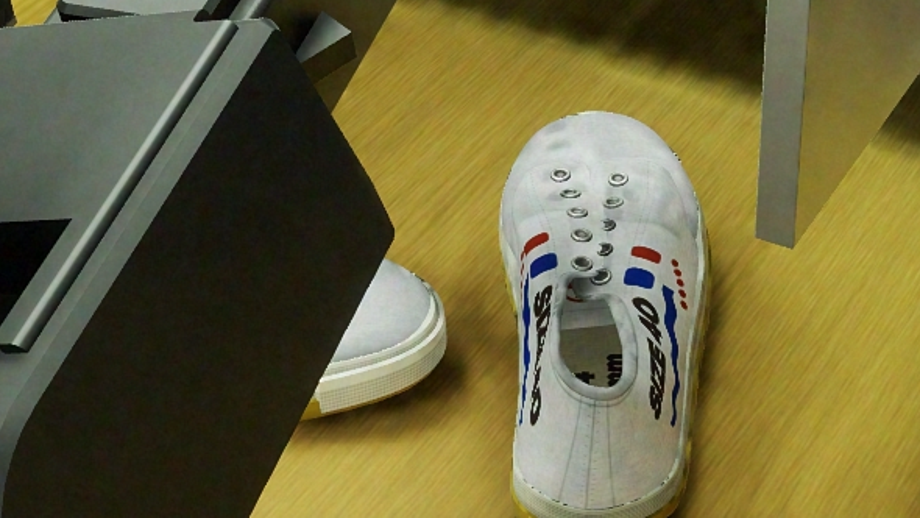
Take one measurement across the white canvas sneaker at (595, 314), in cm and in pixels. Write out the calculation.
Physical size ≈ 8.4 cm
Endpoints: (513, 314), (709, 314)
Size in pixels = 709 - 513 = 196 px
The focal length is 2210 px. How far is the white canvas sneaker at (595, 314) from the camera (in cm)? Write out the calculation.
Depth = focal length · physical size / size in pixels = 2210 · 8.4 / 196 = 94.7 cm
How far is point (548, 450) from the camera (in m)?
0.843
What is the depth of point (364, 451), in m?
0.900
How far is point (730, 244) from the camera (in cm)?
102.5
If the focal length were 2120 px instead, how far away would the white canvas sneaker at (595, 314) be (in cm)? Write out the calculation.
Depth = focal length · physical size / size in pixels = 2120 · 8.4 / 196 = 90.9 cm
